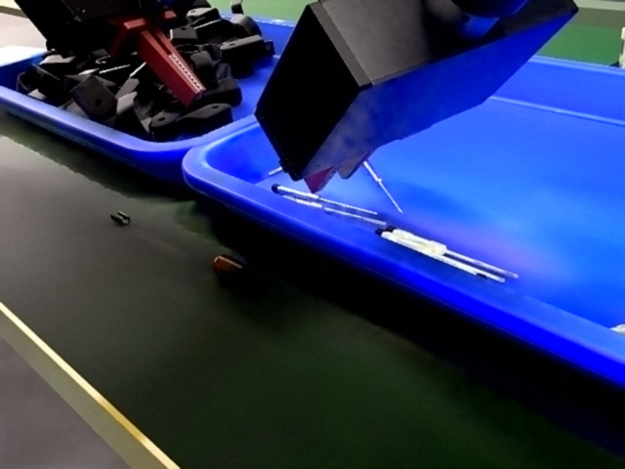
Less than 1 m between the lens and the pin located at (368, 166)? Yes.
Less than 1 m between the lens and the spot at (206, 56)? Yes.
Less than 0.4 m between the lens and the spot at (365, 24)? Yes.
Less than 0.2 m between the lens and the spot at (401, 63)? No.
Less than 0.7 m between the lens and the spot at (571, 179)? Yes.
